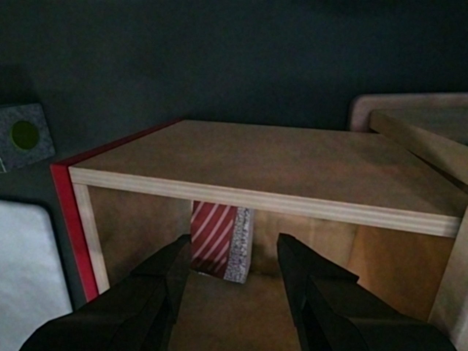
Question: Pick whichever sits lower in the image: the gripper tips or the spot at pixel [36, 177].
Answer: the gripper tips

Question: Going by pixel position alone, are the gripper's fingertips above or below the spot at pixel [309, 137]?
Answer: below

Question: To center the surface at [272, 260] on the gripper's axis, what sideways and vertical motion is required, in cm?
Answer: 2.6 cm right and 3.9 cm down

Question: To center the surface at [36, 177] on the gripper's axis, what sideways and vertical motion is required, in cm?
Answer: 15.2 cm left and 0.7 cm up

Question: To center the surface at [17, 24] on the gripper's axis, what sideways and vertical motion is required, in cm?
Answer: 13.1 cm left and 10.9 cm up

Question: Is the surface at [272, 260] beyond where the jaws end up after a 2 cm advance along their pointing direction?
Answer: yep

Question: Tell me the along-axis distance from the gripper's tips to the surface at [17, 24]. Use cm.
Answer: 6.8 cm

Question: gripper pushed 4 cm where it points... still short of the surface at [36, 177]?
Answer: yep

